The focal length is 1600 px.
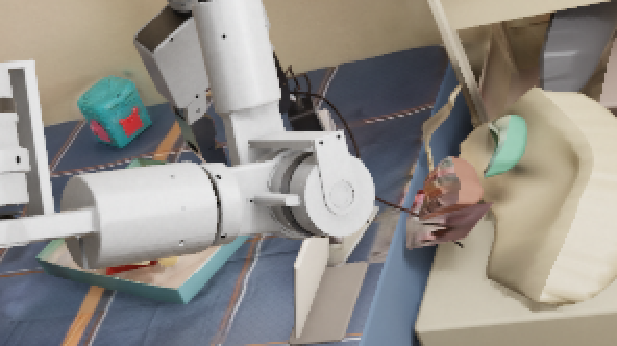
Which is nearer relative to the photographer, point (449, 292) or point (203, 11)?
point (203, 11)

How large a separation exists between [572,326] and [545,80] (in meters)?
0.312

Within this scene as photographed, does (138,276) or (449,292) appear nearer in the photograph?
(449,292)

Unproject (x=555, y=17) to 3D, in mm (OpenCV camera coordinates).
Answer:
(308, -195, 2027)

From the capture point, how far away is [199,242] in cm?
157.2

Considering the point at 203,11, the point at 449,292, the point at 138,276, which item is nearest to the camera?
the point at 203,11

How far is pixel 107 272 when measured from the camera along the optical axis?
7.073ft

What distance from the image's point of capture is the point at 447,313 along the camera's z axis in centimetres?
196.1

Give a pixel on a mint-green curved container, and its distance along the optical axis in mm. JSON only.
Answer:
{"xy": [515, 132], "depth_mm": 2004}

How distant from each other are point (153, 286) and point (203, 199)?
523 millimetres

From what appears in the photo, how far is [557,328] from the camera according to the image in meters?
1.897

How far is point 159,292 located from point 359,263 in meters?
0.273

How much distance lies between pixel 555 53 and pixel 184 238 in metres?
0.642

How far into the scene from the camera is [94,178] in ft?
5.007

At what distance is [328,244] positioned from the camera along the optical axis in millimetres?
1994

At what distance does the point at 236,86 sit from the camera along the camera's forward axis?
1668 millimetres

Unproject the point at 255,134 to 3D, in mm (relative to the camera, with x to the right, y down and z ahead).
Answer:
(-56, -41, 1698)

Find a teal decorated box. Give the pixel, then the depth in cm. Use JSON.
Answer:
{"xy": [121, 126], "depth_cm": 244.1}

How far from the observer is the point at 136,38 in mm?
1809
